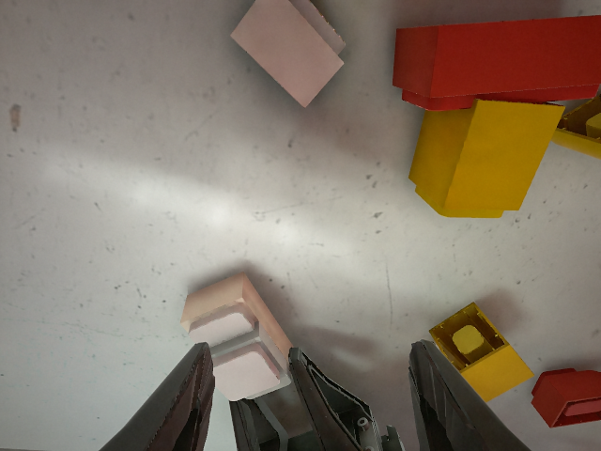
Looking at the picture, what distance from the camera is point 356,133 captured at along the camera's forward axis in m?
0.135

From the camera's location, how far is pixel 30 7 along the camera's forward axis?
0.103 meters

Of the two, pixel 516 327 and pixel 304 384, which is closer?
pixel 304 384

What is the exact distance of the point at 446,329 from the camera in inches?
7.87

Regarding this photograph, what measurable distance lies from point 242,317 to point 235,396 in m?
0.043

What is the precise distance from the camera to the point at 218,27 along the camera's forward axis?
0.111 m

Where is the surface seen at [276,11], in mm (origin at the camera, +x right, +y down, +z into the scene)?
(-7, -64, 98)

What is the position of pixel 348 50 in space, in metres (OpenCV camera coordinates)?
(0.018, -0.064, 0.120)

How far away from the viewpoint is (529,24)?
0.307 ft

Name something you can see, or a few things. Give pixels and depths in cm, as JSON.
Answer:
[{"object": "yellow toy brick", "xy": [491, 171], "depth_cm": 11.6}, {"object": "long white toy brick", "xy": [214, 310], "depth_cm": 14.7}, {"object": "small white toy brick", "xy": [310, 41], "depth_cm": 10.3}, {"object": "red toy brick", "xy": [558, 44], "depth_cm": 9.7}]

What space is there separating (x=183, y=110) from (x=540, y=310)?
0.231m

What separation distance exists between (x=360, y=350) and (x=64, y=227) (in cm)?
16.9

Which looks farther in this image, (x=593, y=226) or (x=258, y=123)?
(x=593, y=226)

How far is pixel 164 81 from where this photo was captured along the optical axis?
4.61 inches

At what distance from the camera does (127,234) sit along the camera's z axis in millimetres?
144

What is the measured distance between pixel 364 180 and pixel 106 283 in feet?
0.425

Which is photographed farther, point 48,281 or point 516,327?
point 516,327

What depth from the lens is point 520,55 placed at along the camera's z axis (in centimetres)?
9.8
